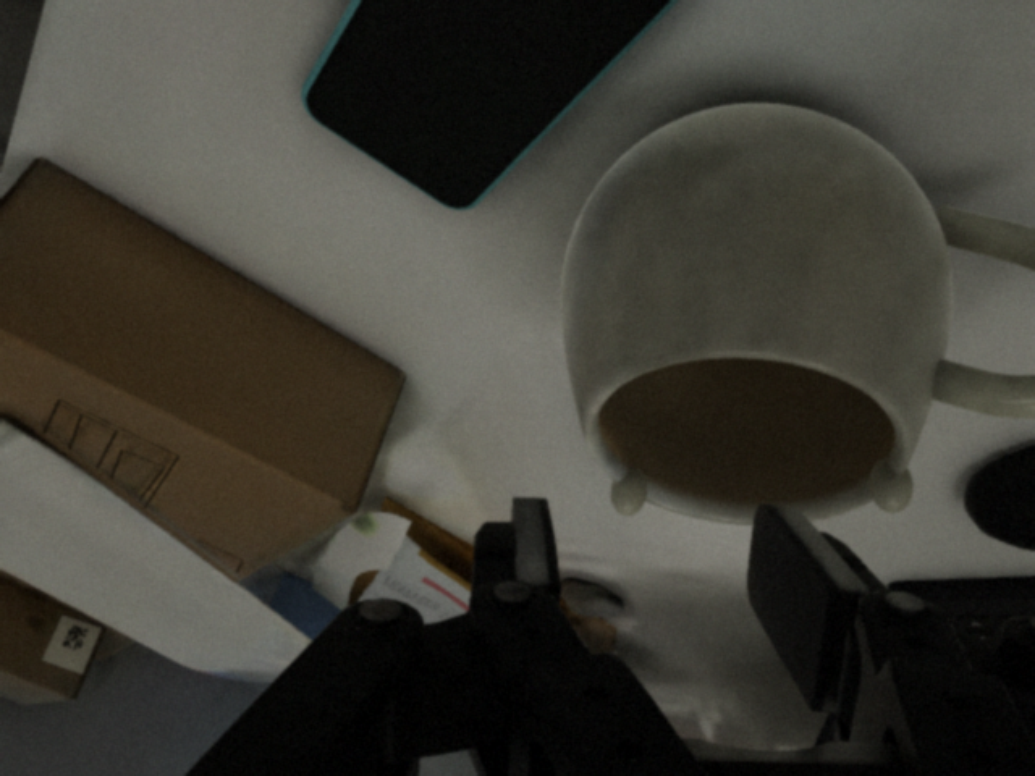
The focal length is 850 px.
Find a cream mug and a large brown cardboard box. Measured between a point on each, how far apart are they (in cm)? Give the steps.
Cream mug: at (692, 387), depth: about 31.4 cm
Large brown cardboard box: at (290, 409), depth: about 37.2 cm
Gap in the image plane: about 16.4 cm
Depth gap = 37.2 - 31.4 = 5.8 cm
Total distance = sqrt(gap in the image plane^2 + depth gap^2) = sqrt(16.4^2 + 5.8^2) = 17.4 cm
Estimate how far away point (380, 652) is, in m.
0.107
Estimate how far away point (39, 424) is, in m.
0.367
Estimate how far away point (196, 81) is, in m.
0.304
